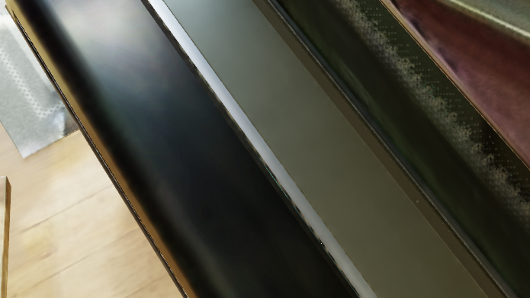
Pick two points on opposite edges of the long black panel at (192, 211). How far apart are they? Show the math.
Physical span ≈ 19.3 cm
Edges: (153, 240), (262, 162)
Span in the image = √((262 - 153)² + (240 - 162)²) = 134 px
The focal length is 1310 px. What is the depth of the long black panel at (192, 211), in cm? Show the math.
Distance from the camera = focal length × physical span / span in the image = 1310 × 19.3 / 134 = 188.7 cm
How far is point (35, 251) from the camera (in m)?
2.832
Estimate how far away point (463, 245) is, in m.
1.720
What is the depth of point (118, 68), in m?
2.042
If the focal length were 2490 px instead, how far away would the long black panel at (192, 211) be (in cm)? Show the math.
Distance from the camera = focal length × physical span / span in the image = 2490 × 19.3 / 134 = 358.6 cm
